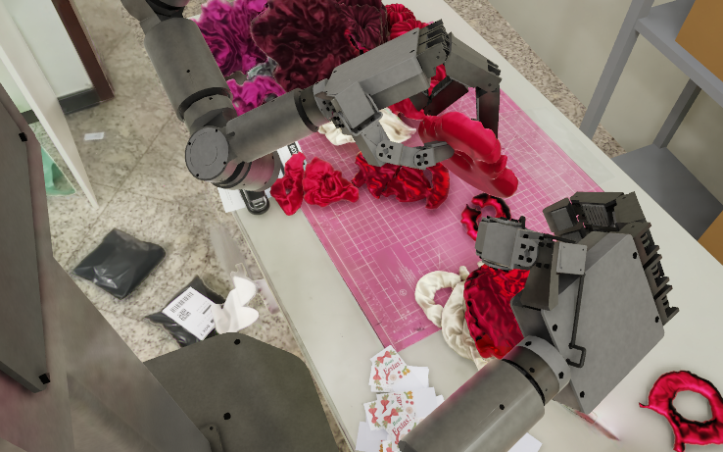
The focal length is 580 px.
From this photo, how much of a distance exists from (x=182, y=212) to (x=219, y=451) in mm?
1000

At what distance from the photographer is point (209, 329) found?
5.025 ft

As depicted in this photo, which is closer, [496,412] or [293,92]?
[496,412]

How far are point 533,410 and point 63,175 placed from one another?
5.873ft

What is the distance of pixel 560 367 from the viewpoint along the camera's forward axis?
39.3 centimetres

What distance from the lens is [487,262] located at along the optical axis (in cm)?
45.1

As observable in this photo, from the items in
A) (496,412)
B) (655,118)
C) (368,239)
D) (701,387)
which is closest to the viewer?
(496,412)

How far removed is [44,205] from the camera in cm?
48.3

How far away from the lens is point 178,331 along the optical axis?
154.4cm

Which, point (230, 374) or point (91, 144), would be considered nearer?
point (230, 374)

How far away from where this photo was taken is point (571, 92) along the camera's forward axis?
2.145 meters

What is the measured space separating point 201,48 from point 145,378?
40.7 centimetres

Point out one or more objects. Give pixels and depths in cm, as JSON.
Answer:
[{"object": "burgundy scrunchie", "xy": [352, 21], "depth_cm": 98.0}, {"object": "red satin scrunchie", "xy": [483, 145], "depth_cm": 52.0}]

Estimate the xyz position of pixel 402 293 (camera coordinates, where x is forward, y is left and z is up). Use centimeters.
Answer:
(83.2, -5.9, -9.8)

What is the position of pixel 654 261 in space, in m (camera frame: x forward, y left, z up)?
(0.443, -0.227, -0.027)

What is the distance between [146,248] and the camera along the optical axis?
68.30 inches

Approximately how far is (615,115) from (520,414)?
1836 millimetres

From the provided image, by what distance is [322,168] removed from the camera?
0.939 meters
